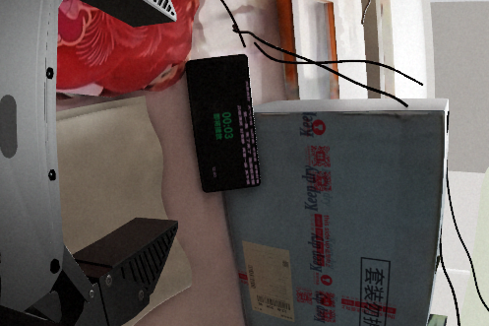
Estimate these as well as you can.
What's the overall length of the black smartphone at (231, 151)? Measure in centimeters. Tell me briefly. -> 15.4 cm.
Ignore everything else; how wide is the black smartphone at (231, 151)? Measure in centimeters. Tell me briefly. -> 7.0 cm wide.
